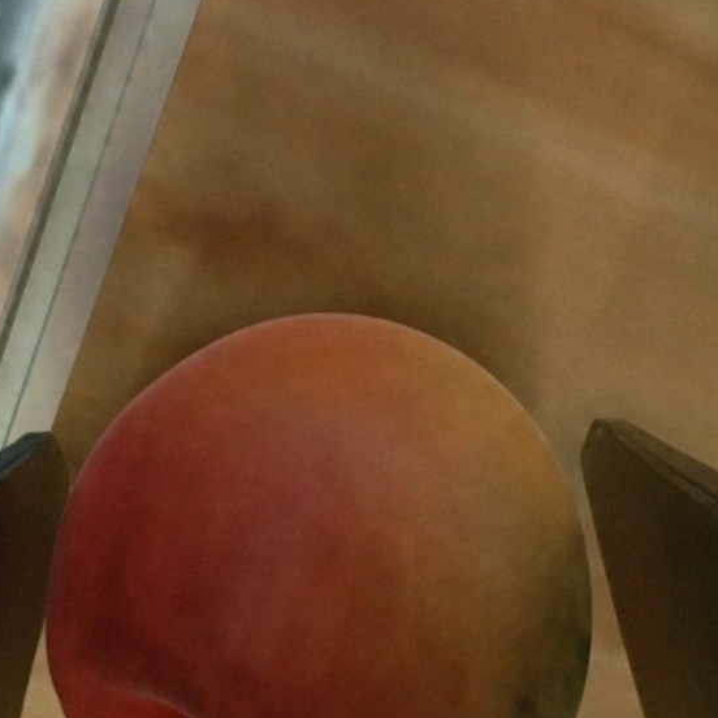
Measured from the camera, the peach at (199,621) is 10 centimetres away.
The picture puts the spot at (347,615) at a depth of 10 centimetres.
The spot at (164,141) sits 15 centimetres from the camera.
The depth of the spot at (22,172) minus the depth of the spot at (399,173) comes out to 4 centimetres.
